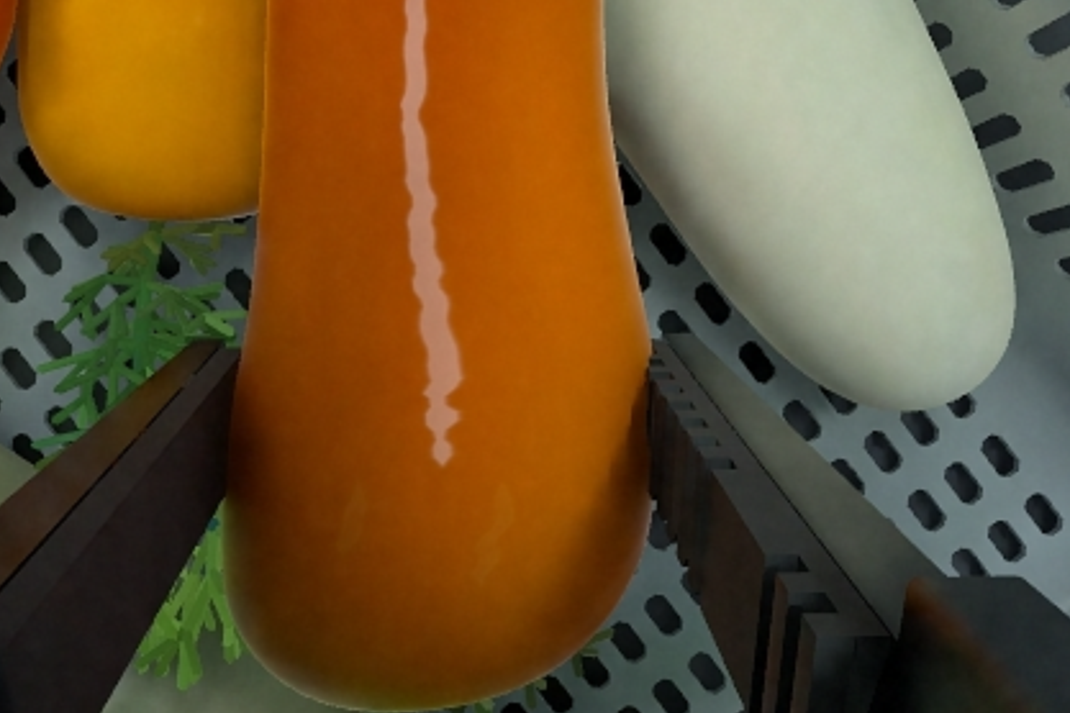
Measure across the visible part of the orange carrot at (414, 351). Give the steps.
Actual size ~ 4.1 cm
Edge pixels: (241, 351), (651, 351)
Apparent size = 651 - 241 = 410 px
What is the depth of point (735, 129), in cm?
9.9
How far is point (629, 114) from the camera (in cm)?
10.7
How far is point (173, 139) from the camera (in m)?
0.096
